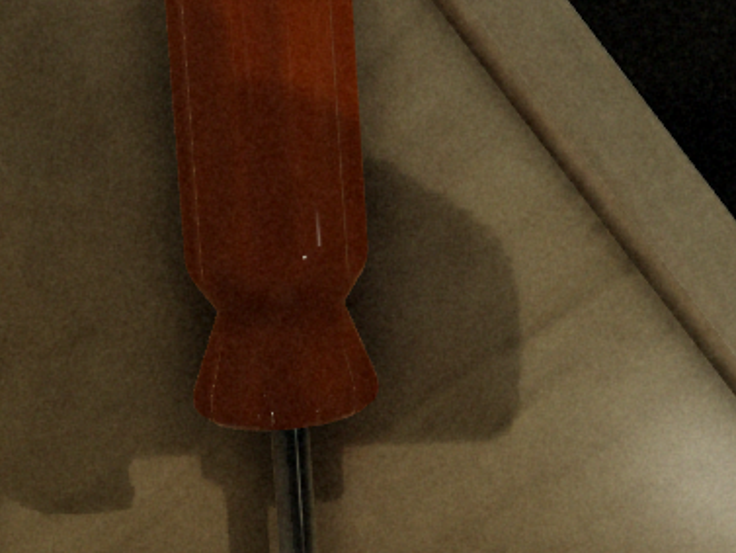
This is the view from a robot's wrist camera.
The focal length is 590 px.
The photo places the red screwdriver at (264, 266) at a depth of 8.4cm.
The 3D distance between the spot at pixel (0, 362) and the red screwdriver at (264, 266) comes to 6.4cm.
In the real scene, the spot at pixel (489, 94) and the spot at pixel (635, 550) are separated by 9.3cm, point to point.
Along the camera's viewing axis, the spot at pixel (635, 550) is 11.9cm out.
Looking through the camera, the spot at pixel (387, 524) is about 11.5cm away.
